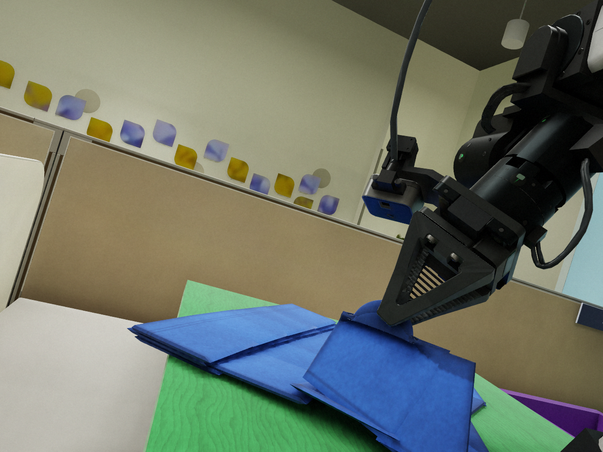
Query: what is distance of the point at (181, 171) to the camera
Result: 0.716 meters
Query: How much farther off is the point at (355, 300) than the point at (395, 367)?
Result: 0.541 meters
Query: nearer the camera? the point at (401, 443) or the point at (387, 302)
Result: The point at (401, 443)
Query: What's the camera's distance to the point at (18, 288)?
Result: 0.659 meters
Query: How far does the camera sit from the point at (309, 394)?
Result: 0.293 meters
